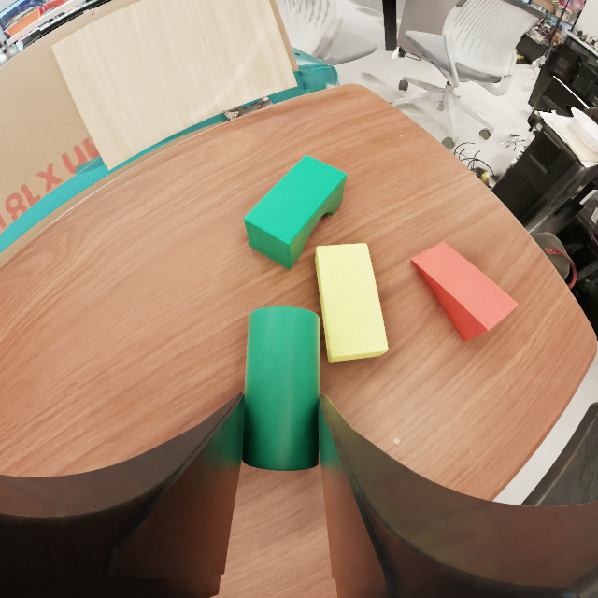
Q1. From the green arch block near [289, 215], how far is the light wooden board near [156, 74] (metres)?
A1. 0.218 m

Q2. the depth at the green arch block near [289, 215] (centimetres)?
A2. 14.9 cm

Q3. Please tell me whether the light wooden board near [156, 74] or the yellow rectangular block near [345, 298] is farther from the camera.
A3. The light wooden board

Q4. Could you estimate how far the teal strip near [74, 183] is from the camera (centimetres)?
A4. 21.9 cm

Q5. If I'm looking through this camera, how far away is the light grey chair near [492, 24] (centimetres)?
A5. 65.8 cm

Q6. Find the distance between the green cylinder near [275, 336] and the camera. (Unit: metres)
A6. 0.108 m

